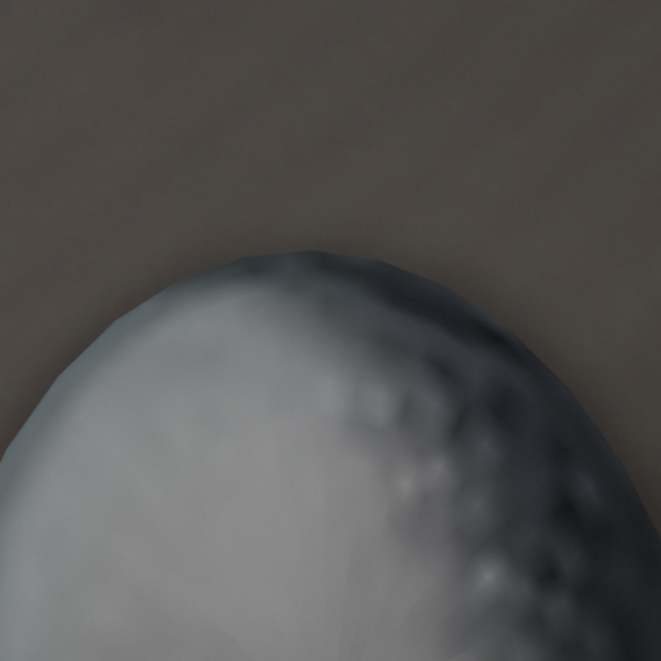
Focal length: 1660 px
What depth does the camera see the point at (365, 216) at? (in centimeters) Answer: Around 13.0 cm.
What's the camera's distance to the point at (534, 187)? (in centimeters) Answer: Around 13.2 cm.
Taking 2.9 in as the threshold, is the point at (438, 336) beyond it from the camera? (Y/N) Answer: Y.
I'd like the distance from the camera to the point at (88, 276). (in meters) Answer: Around 0.127 m.
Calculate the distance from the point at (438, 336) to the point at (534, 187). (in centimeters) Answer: Around 3.7 cm.
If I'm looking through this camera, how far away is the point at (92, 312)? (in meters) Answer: Around 0.126 m.
